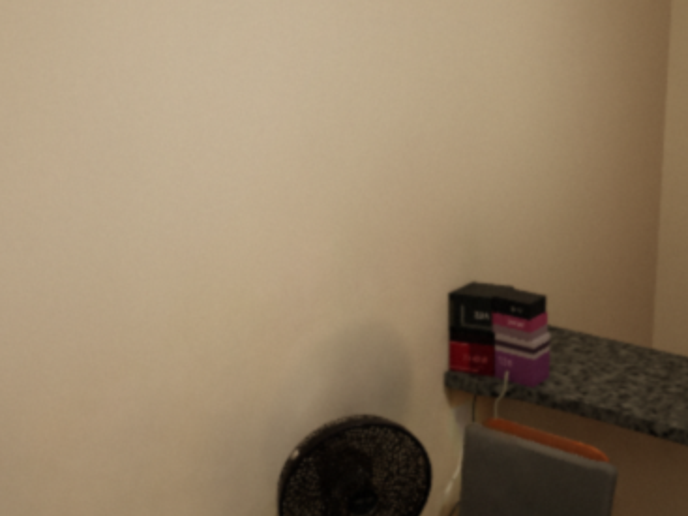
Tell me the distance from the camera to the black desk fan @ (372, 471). Along the camera's viewing axis, the black desk fan @ (372, 471) is 7.3 feet out.
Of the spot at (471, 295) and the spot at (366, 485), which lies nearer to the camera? Between the spot at (471, 295) and the spot at (366, 485), the one more in the foreground is the spot at (366, 485).
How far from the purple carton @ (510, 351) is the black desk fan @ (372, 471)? The purple carton @ (510, 351) lies at a distance from the black desk fan @ (372, 471) of about 2.8 feet.
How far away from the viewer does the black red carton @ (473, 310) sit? The camera sees the black red carton @ (473, 310) at a depth of 9.7 feet.
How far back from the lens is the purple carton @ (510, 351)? The image puts the purple carton @ (510, 351) at a depth of 9.6 feet.
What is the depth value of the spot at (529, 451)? The scene depth at the spot at (529, 451) is 8.9 feet.
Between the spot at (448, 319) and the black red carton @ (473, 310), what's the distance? The distance of the spot at (448, 319) from the black red carton @ (473, 310) is about 0.3 feet.
